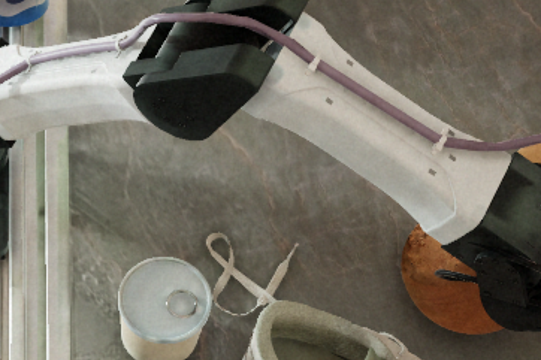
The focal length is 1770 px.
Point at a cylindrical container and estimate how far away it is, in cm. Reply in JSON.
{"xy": [181, 299], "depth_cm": 142.2}
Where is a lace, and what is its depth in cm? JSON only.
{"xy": [251, 287], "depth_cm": 151.1}
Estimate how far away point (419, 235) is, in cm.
145.9
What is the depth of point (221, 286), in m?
1.512
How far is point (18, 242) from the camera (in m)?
1.539
